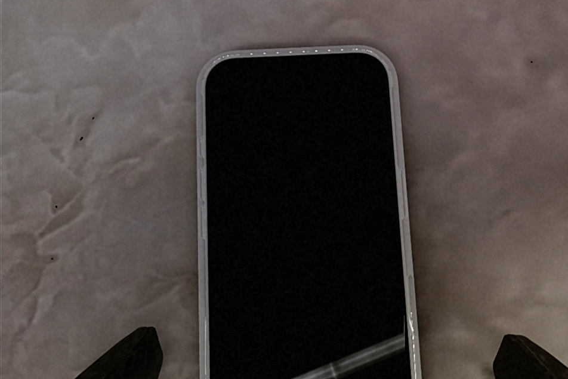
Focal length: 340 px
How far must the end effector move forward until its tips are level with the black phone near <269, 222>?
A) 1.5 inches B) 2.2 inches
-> A
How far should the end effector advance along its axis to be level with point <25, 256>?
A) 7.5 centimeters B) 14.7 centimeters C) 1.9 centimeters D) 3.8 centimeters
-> D
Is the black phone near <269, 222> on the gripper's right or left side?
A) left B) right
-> A
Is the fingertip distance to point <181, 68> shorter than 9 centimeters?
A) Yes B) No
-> B
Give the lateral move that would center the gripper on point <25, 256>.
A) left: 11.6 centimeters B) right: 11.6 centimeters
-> A
